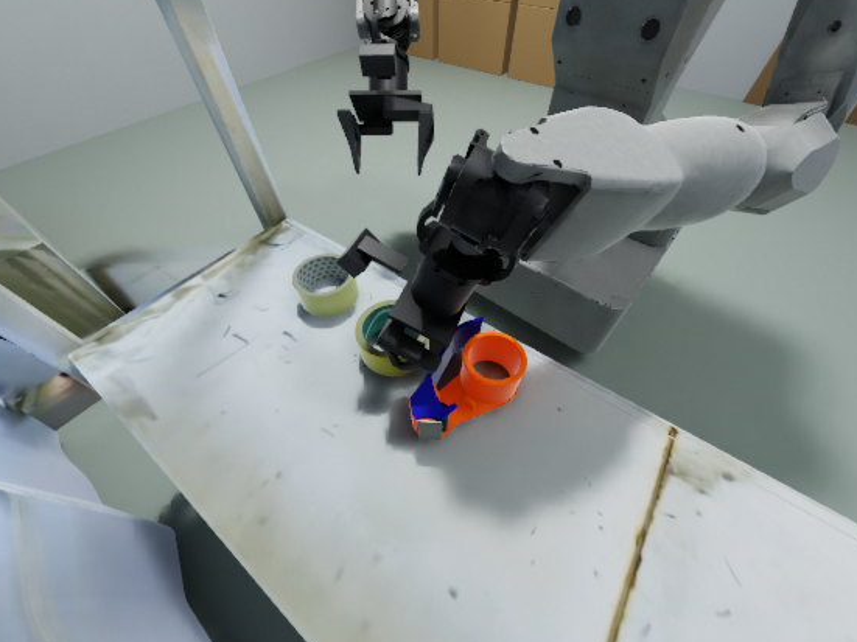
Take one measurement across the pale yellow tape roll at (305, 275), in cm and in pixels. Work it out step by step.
Real span: about 9.9 cm
Edges: (311, 256), (340, 313)
Span in the image = sqrt((340 - 311)^2 + (313 - 256)^2) = 64 px
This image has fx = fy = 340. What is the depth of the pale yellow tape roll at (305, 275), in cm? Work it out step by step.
Distance from the camera = focal length * real span / span in the image = 340 * 9.9 / 64 = 52.6 cm
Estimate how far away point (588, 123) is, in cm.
25.1
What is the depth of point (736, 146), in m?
0.306
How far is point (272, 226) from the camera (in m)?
0.634
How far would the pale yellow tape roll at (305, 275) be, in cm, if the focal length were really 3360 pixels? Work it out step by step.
Distance from the camera = focal length * real span / span in the image = 3360 * 9.9 / 64 = 519.8 cm
